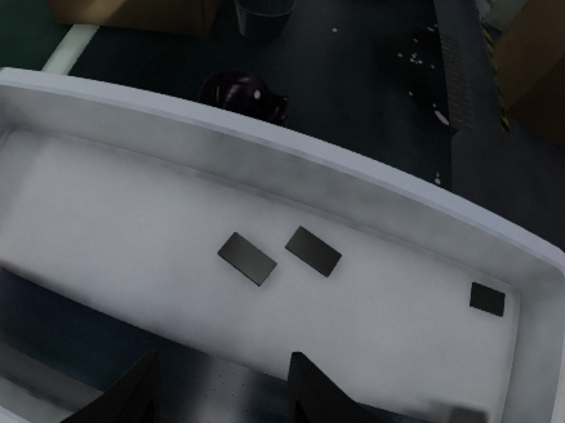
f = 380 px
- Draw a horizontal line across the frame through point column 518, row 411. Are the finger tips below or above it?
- above
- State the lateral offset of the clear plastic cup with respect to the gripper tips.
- 1.1 in to the right
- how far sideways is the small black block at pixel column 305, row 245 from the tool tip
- 1.7 in to the right
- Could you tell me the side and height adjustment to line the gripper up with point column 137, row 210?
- 1.9 in to the left; 0.5 in up
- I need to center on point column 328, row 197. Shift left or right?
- right
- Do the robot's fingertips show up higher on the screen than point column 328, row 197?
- no
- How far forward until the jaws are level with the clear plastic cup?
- 11.8 in
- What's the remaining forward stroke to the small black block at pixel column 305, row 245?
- 3.7 in
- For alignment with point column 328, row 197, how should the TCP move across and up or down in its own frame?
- 2.1 in to the right; 0.9 in up
